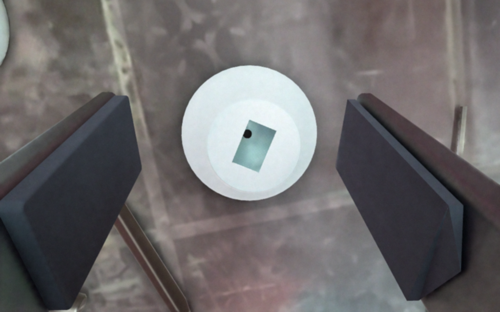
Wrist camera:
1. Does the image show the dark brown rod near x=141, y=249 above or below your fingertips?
Below
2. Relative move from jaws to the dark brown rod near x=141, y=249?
4.5 centimeters left, then 6.9 centimeters down, then 2.5 centimeters forward
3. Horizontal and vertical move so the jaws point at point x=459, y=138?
10.0 centimeters right, then 2.6 centimeters down
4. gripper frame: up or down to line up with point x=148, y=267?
Down
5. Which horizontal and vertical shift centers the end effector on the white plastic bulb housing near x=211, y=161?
0.8 centimeters left, then 1.2 centimeters down
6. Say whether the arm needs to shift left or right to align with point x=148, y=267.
Left
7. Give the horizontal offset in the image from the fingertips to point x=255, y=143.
0.7 centimeters right
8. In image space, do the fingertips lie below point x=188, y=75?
Yes
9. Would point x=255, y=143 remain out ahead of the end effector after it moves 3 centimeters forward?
Yes
